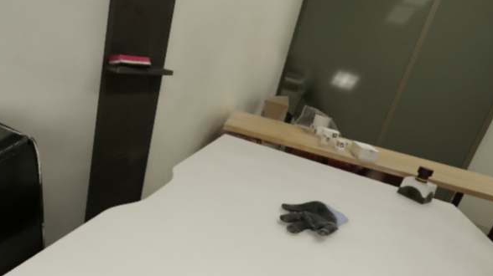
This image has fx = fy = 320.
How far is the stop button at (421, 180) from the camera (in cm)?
96.9
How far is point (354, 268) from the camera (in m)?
0.539
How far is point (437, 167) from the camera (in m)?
1.849
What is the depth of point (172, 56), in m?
1.221
